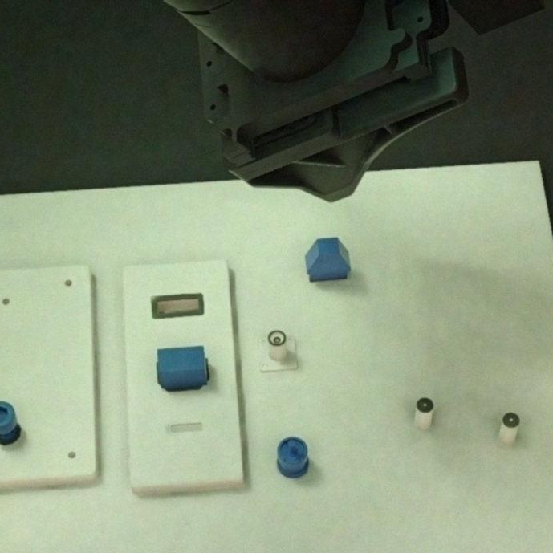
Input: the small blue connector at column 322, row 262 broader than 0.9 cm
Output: Yep
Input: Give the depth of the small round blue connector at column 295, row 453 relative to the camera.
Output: About 71.7 cm
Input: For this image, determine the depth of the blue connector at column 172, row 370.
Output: About 72.1 cm
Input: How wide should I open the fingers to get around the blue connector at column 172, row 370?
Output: About 2.2 cm
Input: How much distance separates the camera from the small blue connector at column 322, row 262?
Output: About 75.6 cm
